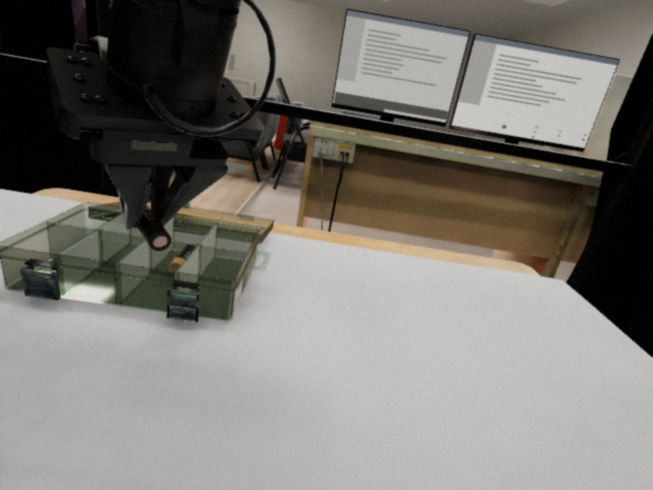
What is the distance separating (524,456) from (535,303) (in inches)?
10.35

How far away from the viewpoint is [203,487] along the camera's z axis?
20.8 centimetres

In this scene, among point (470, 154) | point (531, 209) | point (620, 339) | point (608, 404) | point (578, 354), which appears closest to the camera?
point (608, 404)

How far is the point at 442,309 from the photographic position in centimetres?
43.1

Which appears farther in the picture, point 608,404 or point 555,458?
point 608,404

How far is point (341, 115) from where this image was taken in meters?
1.205

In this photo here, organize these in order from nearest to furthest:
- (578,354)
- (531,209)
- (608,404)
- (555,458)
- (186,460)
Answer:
1. (186,460)
2. (555,458)
3. (608,404)
4. (578,354)
5. (531,209)

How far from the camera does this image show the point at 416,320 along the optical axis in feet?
1.320

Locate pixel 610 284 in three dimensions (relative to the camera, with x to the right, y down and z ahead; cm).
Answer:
(114.7, 15.9, 161.1)

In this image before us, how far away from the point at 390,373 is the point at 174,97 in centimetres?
24.7

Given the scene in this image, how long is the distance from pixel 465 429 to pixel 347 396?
84mm

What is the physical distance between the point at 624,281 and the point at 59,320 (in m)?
1.906

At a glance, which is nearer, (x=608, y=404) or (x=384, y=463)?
(x=384, y=463)

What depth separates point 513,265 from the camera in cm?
65.6

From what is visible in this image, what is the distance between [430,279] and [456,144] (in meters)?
0.862

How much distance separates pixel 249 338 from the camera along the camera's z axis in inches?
13.00

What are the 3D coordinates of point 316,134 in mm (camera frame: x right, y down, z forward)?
(-39, -451, 1627)

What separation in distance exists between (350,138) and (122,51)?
1.494 metres

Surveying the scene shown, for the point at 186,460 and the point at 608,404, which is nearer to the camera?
the point at 186,460

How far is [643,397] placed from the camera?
343 mm

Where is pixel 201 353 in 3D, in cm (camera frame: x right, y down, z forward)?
(-9.5, 8.3, 30.3)

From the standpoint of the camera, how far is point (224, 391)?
272 mm

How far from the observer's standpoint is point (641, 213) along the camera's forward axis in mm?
1453
